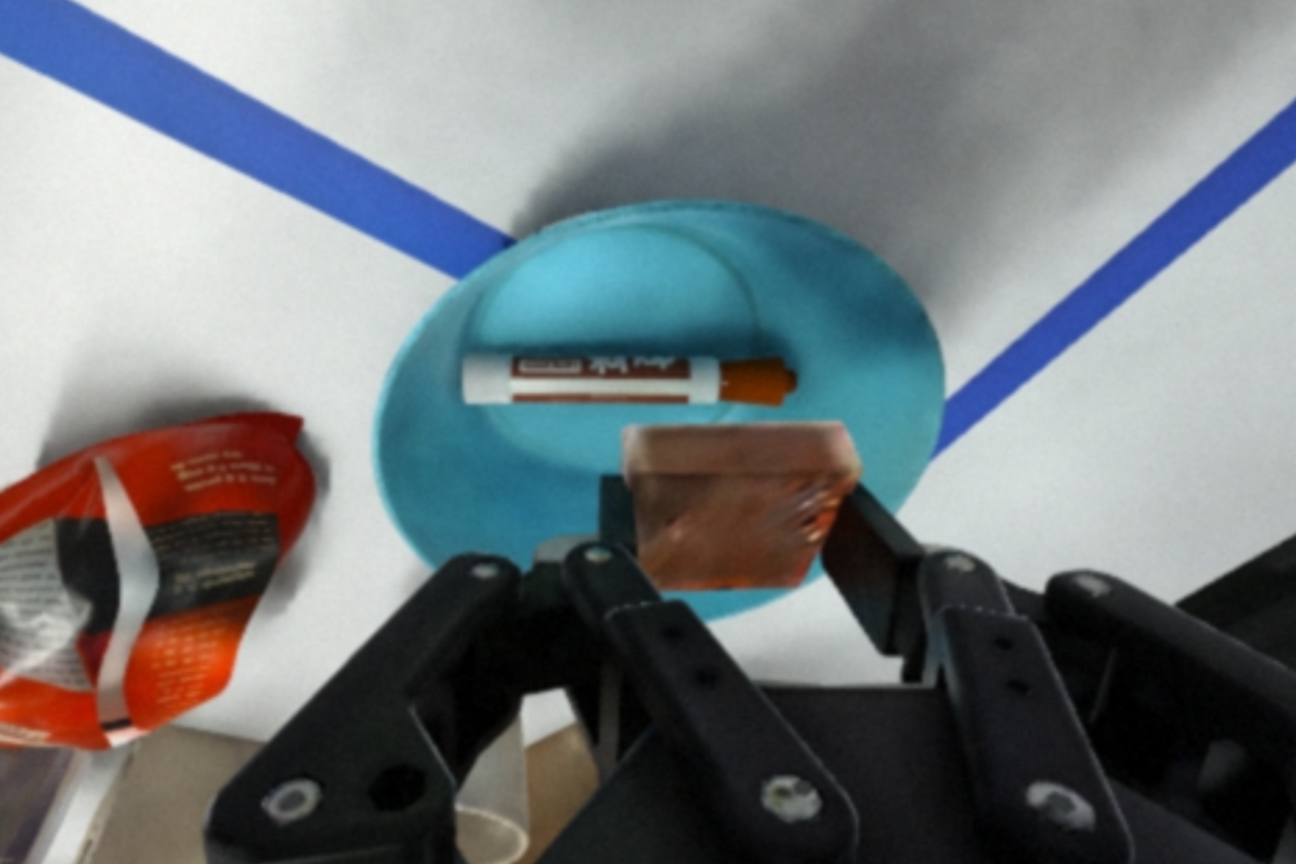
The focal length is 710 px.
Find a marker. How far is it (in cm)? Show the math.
Pixel: (620, 383)
Opposite edges: (463, 379), (719, 379)
Apparent size = 719 - 463 = 256 px
Physical size ≈ 9.1 cm
Depth = focal length · physical size / apparent size = 710 · 9.1 / 256 = 25.2 cm
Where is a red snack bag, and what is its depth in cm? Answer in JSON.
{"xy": [188, 528], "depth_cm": 26.3}
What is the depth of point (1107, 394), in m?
0.311
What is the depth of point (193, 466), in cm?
25.9
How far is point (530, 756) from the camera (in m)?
0.463
